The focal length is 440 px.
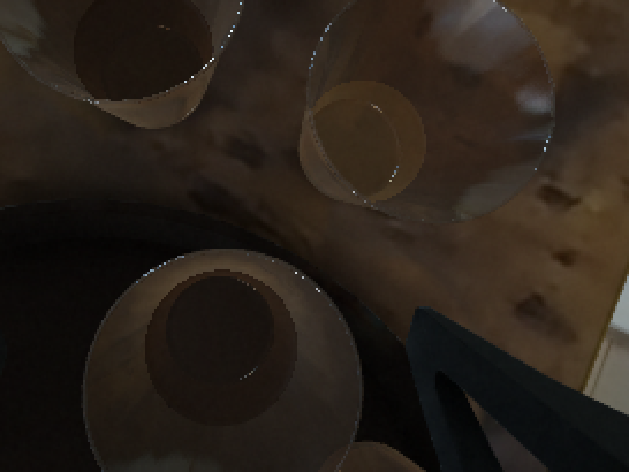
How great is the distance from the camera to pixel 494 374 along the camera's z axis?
0.291 ft

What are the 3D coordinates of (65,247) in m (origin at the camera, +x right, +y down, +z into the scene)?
(-0.118, 0.003, 0.188)

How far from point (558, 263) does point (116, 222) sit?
21.5 centimetres

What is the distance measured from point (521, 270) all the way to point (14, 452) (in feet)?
0.826

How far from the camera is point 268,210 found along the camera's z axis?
0.700 ft

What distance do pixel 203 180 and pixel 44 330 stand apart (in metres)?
0.100

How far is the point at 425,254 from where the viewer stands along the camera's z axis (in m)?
0.232

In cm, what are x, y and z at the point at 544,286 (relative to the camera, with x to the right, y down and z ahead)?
(10.6, 2.1, 24.7)

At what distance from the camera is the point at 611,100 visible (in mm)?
256

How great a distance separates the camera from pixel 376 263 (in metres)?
0.227

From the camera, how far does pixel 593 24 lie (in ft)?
0.834

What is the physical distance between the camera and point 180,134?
0.664 feet

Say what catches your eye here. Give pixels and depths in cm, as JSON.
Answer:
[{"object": "plain glass", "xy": [222, 346], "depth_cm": 17.2}]

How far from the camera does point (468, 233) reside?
238 mm
